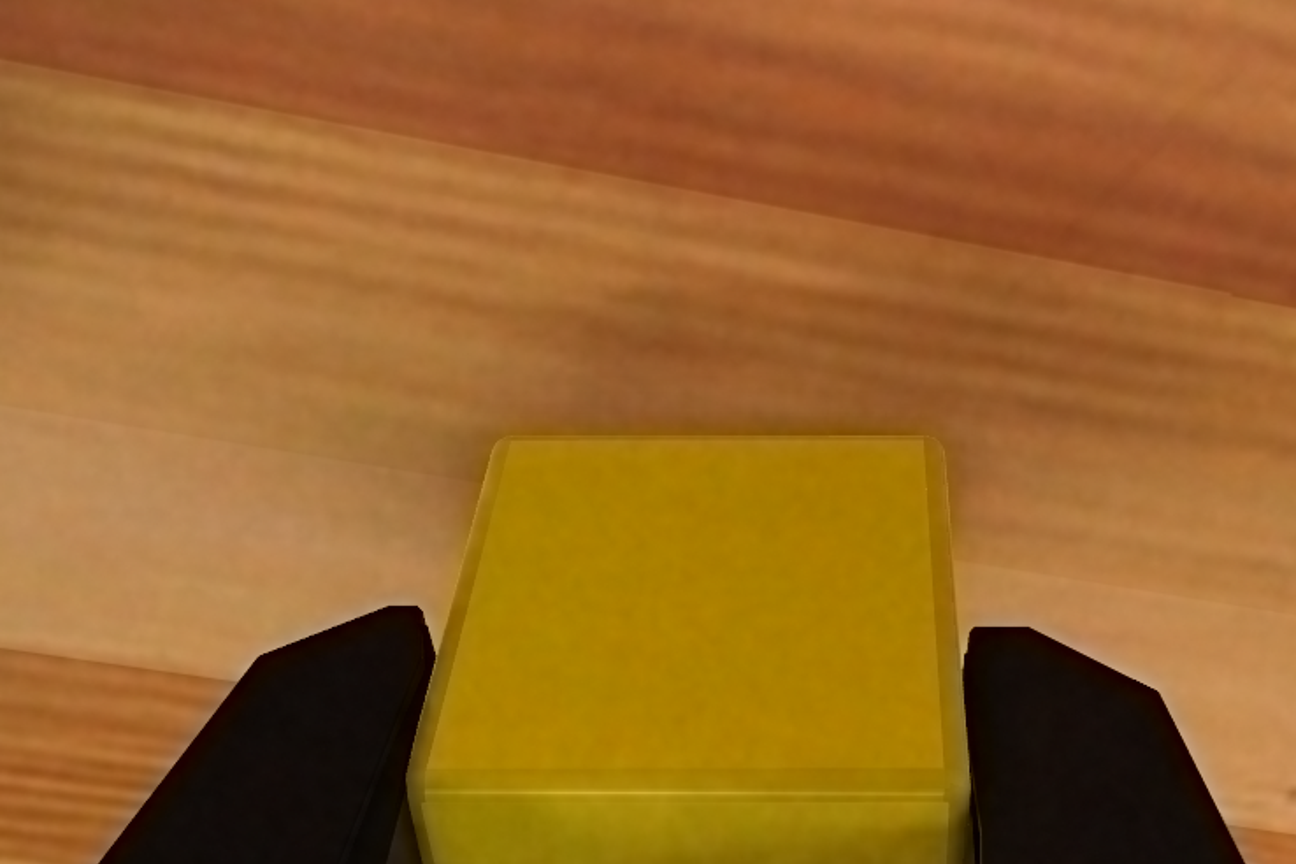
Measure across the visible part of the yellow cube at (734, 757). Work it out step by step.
Real span: about 2.9 cm
Edges: (411, 757), (969, 757)
Span in pixels = 969 - 411 = 558 px
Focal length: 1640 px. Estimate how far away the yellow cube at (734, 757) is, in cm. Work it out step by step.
Depth = focal length * real span / span in pixels = 1640 * 2.9 / 558 = 8.5 cm
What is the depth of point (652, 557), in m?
0.098
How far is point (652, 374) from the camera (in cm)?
13.0
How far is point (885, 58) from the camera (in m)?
0.115
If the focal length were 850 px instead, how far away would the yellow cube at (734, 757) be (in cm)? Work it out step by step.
Depth = focal length * real span / span in pixels = 850 * 2.9 / 558 = 4.4 cm
